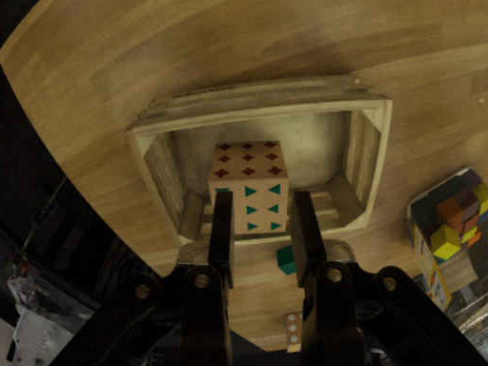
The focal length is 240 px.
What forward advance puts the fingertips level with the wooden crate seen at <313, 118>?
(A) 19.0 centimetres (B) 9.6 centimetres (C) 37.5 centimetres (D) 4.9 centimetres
B
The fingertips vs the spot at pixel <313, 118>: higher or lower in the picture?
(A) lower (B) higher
A
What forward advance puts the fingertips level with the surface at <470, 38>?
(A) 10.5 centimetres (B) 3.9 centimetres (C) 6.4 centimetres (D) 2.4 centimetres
A
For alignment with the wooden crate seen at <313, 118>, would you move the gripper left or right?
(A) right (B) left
A
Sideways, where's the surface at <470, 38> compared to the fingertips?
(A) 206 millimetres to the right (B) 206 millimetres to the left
A
